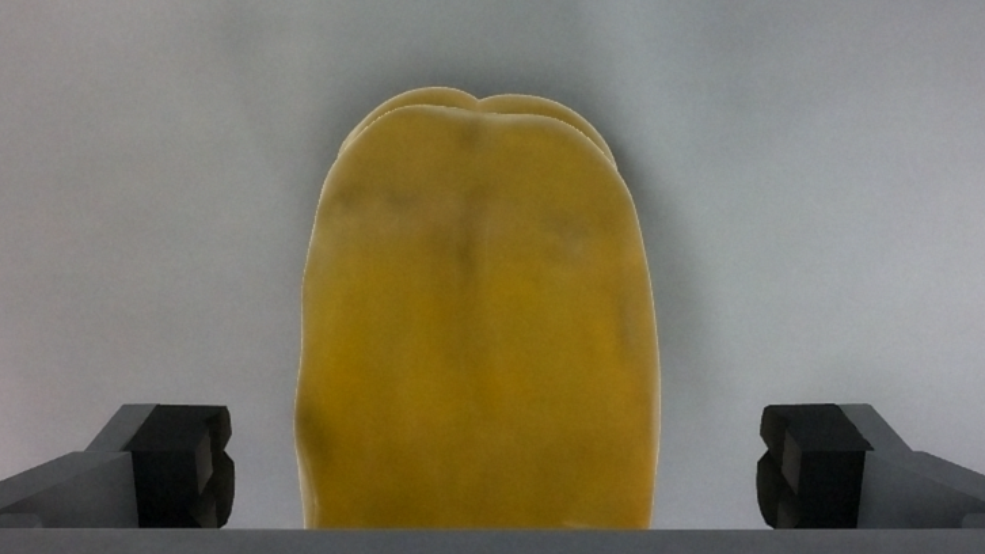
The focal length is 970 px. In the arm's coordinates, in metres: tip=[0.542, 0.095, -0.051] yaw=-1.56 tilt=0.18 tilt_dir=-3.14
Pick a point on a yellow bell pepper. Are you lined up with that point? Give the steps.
Yellow bell pepper: at (533, 417)
Spot straight below the gripper: (494, 398)
Error right in the picture ~ 0.006 m
Error up in the picture ~ -0.003 m
Picture right, in the arm's axes = (cos(yaw), sin(yaw)) = (cos(-1.56), sin(-1.56)) = (0.011, -1.000)
Picture up, in the arm's axes = (-sin(yaw), cos(yaw)) = (1.000, 0.011)
Move = error right * picture right + error up * picture up = 0.006 * (0.011, -1.000) + (-0.003) * (1.000, 0.011) = (-0.003, -0.006) m
Target = tip + move = (0.542, 0.095) + (-0.003, -0.006) = (0.539, 0.089) m
Length of the move = sqrt((-0.003)**2 + (-0.006)**2) = 0.007 m
Lined up (within 0.02 m)? 0.007 < 0.02, so yes
